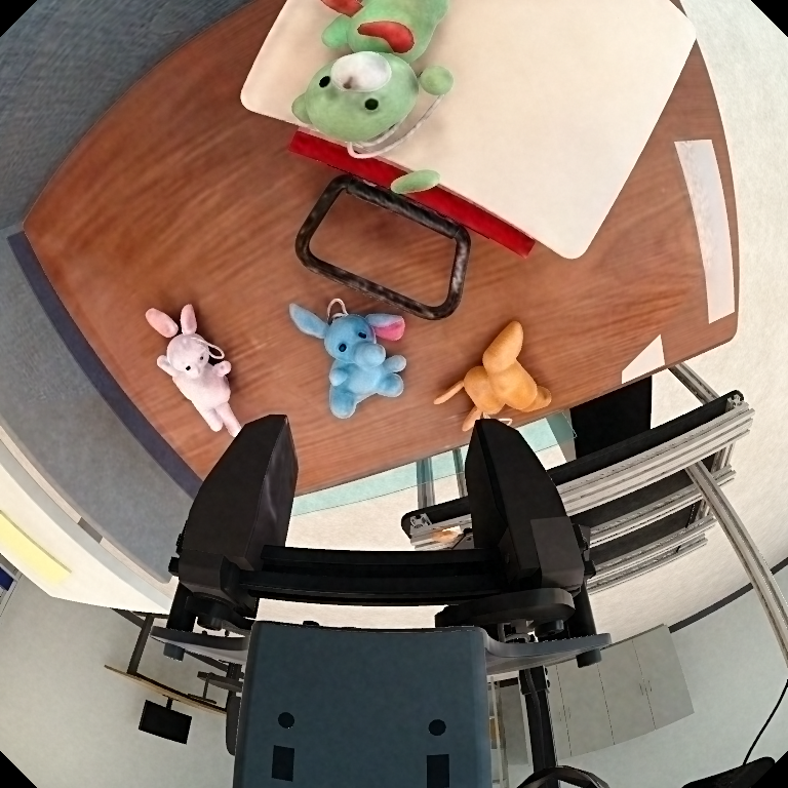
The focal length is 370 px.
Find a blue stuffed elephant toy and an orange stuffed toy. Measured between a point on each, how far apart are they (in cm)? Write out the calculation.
Blue stuffed elephant toy: at (363, 361), depth ≈ 22.3 cm
Orange stuffed toy: at (500, 386), depth ≈ 25.3 cm
Difference in the image plane ≈ 9.5 cm
Depth difference = 25.3 - 22.3 = 3.0 cm
Total distance = sqrt(difference in the image plane^2 + depth difference^2) = sqrt(9.5^2 + 3.0^2) = 10.0 cm
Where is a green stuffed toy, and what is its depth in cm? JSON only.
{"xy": [345, 109], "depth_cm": 8.3}
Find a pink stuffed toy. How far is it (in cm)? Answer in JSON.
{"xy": [203, 381], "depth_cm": 25.6}
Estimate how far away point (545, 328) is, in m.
0.257
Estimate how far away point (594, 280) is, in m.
0.233
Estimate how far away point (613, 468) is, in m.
0.335
